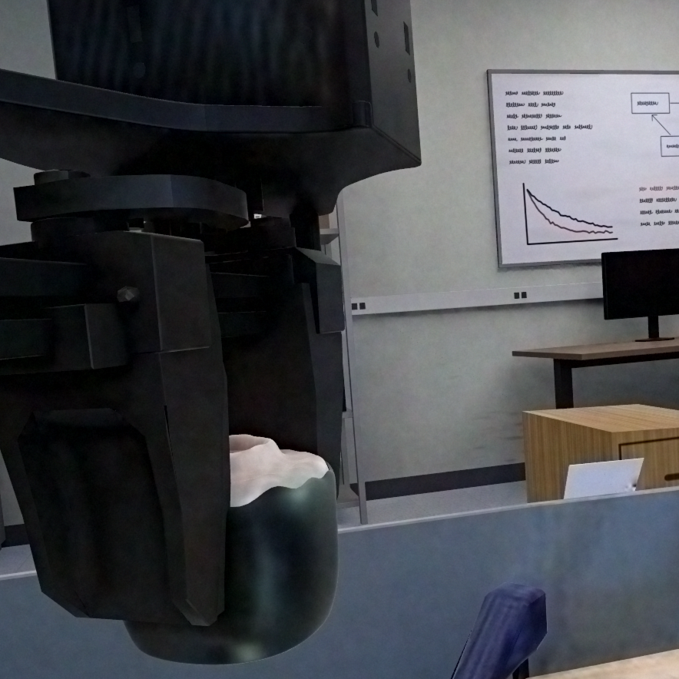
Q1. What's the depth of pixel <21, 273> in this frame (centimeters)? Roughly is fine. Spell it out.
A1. Eight centimetres

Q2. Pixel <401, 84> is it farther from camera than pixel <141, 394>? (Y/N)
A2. Y

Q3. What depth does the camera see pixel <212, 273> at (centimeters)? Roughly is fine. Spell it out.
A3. Eleven centimetres

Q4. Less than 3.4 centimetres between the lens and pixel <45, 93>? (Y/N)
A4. N

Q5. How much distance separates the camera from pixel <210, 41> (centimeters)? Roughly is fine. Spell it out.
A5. Ten centimetres

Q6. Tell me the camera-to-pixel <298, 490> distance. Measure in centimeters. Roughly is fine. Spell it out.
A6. Ten centimetres

